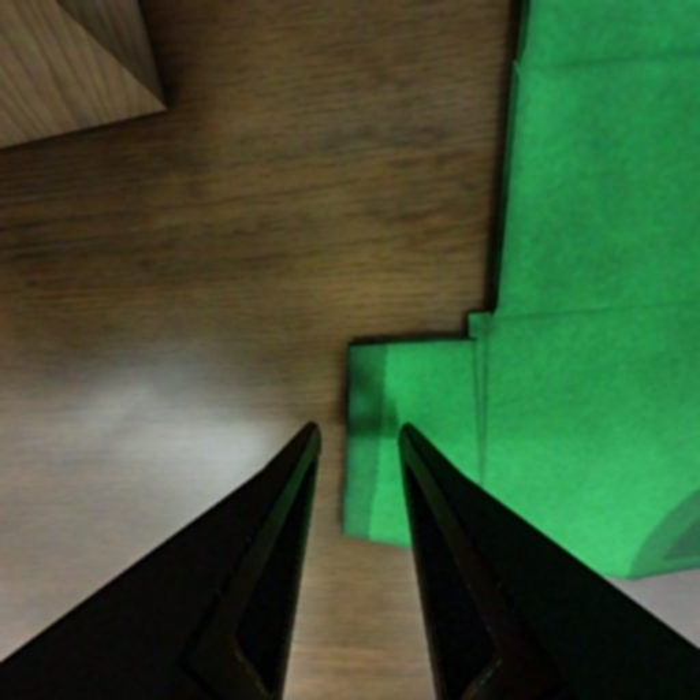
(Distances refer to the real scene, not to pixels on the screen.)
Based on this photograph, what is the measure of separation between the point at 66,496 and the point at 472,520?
0.643ft

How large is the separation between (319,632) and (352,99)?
0.264 m

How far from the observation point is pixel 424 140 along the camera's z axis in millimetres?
78

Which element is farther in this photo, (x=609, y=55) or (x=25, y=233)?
(x=25, y=233)

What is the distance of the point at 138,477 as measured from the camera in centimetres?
11.7

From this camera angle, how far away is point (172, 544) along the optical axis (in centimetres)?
3.8

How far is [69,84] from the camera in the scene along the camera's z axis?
0.066 m

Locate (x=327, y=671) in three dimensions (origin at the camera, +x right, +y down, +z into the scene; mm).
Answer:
(-15, 209, 149)

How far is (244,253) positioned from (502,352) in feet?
0.352

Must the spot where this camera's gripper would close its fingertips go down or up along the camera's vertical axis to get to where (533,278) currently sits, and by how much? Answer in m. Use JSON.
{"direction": "up", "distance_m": 0.060}

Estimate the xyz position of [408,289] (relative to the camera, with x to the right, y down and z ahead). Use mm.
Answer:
(23, -24, 90)

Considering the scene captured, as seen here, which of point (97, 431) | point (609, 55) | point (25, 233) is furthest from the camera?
point (97, 431)

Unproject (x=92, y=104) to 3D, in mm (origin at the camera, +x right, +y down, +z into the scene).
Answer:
(-81, -77, 73)

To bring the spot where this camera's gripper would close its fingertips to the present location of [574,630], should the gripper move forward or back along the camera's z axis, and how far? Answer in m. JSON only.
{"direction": "back", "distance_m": 0.067}

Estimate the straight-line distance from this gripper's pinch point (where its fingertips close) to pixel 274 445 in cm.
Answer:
4.4

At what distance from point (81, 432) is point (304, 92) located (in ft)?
0.572

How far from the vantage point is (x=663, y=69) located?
0.222 feet

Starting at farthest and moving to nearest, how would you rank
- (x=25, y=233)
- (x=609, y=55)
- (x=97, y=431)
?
(x=97, y=431) → (x=25, y=233) → (x=609, y=55)

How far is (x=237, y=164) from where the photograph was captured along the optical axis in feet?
0.269

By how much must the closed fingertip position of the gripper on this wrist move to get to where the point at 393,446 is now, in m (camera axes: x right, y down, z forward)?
(0.015, 0.008, 0.007)

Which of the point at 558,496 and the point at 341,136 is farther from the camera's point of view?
the point at 558,496

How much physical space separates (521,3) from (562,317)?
0.319 feet

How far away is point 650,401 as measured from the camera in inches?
3.62

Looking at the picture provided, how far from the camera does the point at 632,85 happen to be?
0.069 meters

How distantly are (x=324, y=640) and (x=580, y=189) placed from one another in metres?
0.258

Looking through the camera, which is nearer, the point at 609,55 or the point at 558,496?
the point at 609,55

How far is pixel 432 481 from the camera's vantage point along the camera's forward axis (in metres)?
0.056
